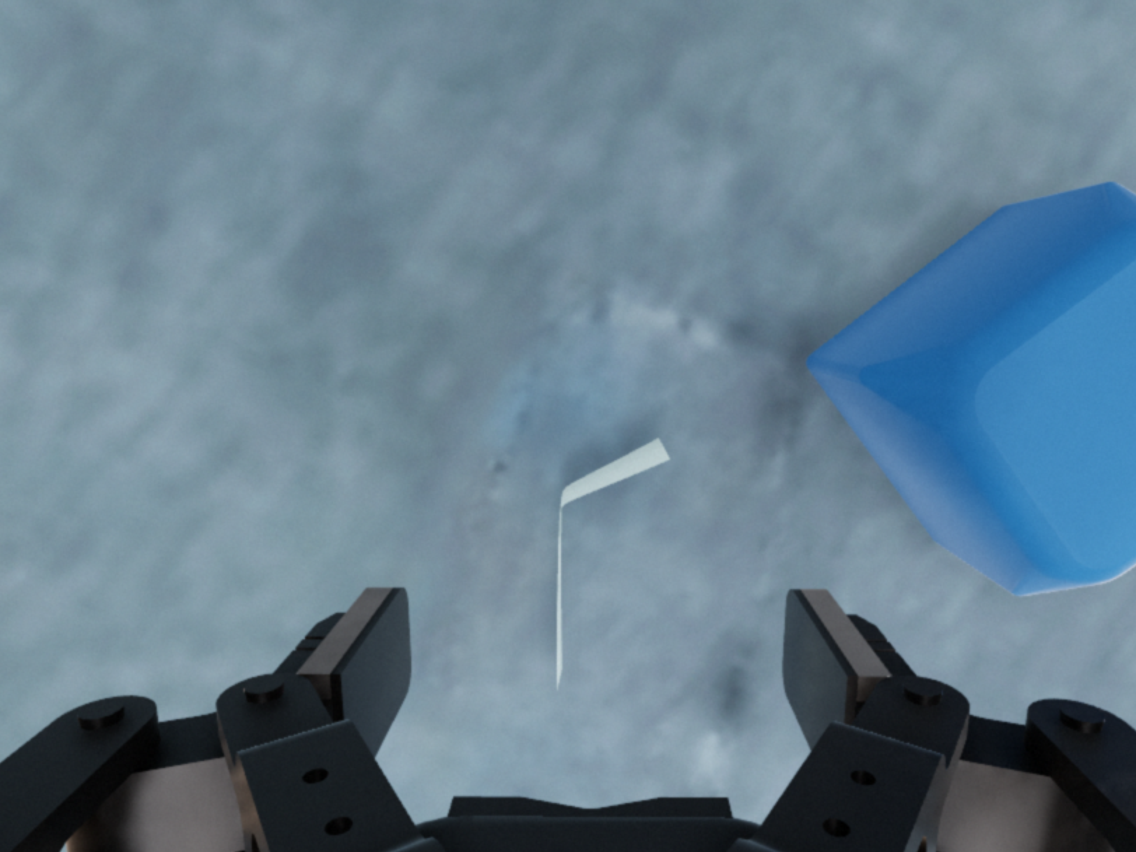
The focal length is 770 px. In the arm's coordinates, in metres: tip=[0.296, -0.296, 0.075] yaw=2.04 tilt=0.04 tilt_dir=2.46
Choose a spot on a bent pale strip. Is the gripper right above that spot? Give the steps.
Bent pale strip: pixel (638, 465)
Going straight down, the gripper lands at: (592, 553)
Error right in the image ≈ 0.011 m
Error up in the image ≈ 0.026 m
Image right, in the arm's axes = (cos(yaw), sin(yaw)) = (cos(2.04), sin(2.04)) = (-0.452, 0.892)
Image up, in the arm's axes = (-sin(yaw), cos(yaw)) = (-0.892, -0.452)
Move = error right * image right + error up * image up = 0.011 * (-0.452, 0.892) + 0.026 * (-0.892, -0.452) = (-0.028, -0.002) m
Goal = tip + move = (0.296, -0.296) + (-0.028, -0.002) = (0.268, -0.298) m
Distance to move = sqrt((-0.028)^2 + (-0.002)^2) = 0.028 m
Lined up (within 0.02 m)? 0.028 >= 0.02, so no
